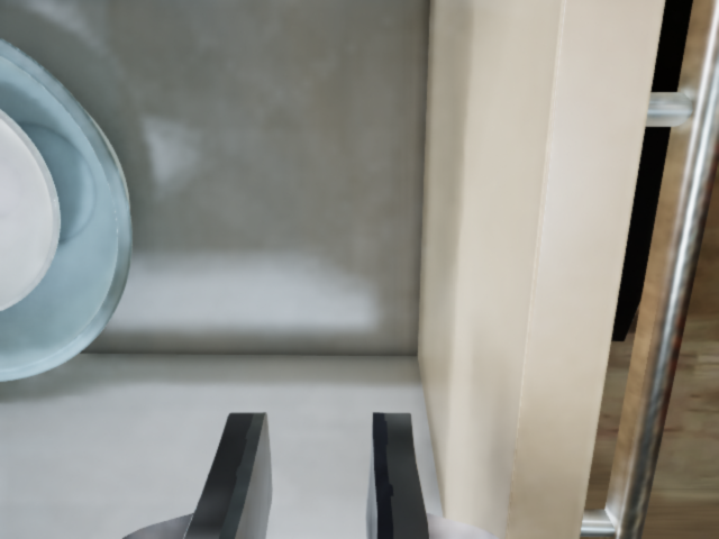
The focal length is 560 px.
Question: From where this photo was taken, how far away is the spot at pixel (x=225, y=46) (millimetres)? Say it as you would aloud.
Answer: Three hundred twenty-four millimetres.

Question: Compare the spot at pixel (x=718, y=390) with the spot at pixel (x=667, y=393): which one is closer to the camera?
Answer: The spot at pixel (x=667, y=393).

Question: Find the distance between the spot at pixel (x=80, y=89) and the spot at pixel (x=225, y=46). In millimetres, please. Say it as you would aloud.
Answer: Ninety-one millimetres.

